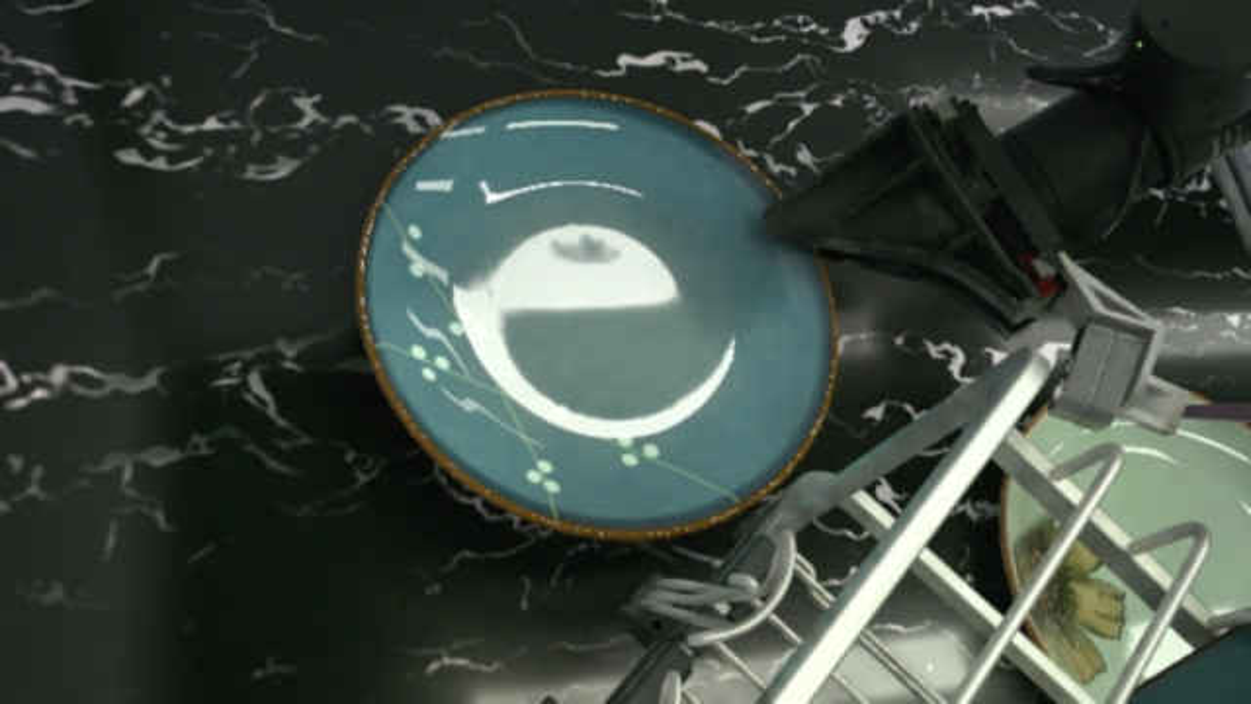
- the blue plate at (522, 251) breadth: 8 inches
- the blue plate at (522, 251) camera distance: 20 inches
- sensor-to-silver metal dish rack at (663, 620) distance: 16 inches
